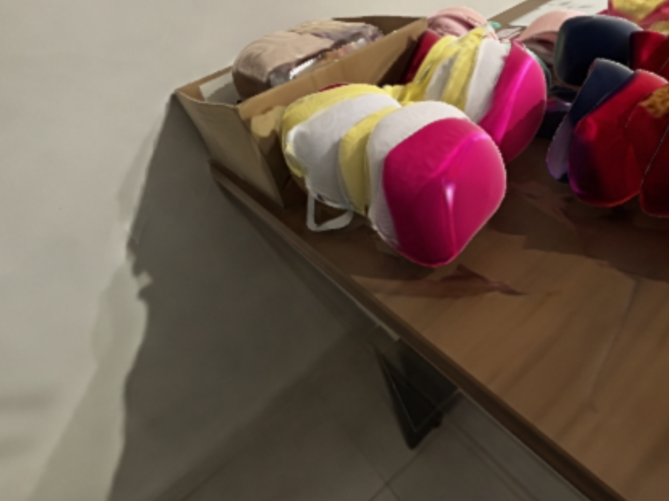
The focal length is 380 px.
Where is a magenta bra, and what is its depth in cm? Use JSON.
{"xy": [457, 192], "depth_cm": 31.0}
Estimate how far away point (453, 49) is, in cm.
43.5
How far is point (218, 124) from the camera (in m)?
0.480
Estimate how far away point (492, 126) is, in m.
0.396
